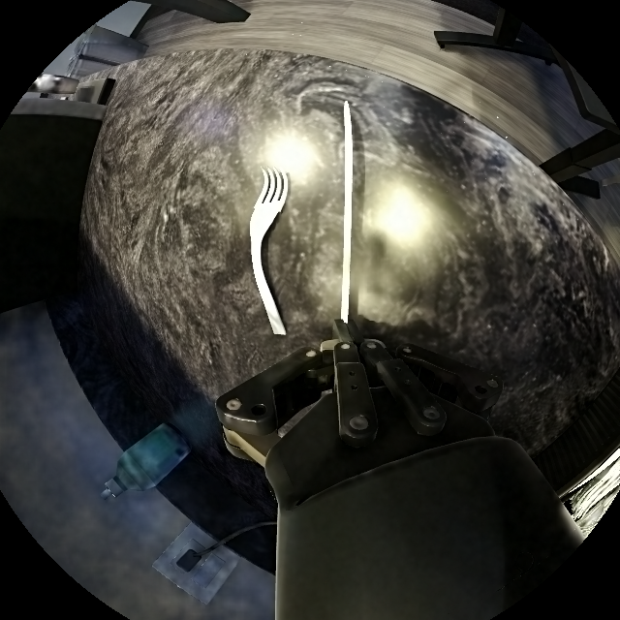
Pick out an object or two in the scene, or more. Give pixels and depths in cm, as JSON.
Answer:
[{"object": "fork", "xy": [258, 228], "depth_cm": 18.7}, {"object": "soap bottle", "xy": [149, 457], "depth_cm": 29.3}, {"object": "white knife", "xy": [347, 251], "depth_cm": 14.5}]

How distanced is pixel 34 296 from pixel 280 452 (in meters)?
0.72

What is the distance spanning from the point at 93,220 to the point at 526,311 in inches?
25.56

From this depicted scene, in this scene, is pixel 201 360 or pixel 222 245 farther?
pixel 201 360

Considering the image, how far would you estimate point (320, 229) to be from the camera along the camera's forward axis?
0.18 meters

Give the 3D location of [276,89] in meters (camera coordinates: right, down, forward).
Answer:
(-0.029, -0.194, 0.155)

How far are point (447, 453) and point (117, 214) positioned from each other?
45.2cm

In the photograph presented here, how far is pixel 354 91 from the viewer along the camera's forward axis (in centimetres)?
13.5

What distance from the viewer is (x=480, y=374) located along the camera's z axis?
0.09 m

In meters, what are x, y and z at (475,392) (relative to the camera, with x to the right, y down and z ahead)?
(0.068, 0.034, 0.082)

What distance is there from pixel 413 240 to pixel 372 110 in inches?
4.09

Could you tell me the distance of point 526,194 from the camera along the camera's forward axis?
0.364ft

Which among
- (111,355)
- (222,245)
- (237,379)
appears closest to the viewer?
(222,245)

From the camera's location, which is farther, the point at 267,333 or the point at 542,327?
the point at 267,333

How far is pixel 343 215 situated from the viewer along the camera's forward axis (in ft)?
0.56

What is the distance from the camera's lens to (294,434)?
73 millimetres

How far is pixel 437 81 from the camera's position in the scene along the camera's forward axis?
0.59 m

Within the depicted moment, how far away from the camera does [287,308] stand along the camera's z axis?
0.684 ft
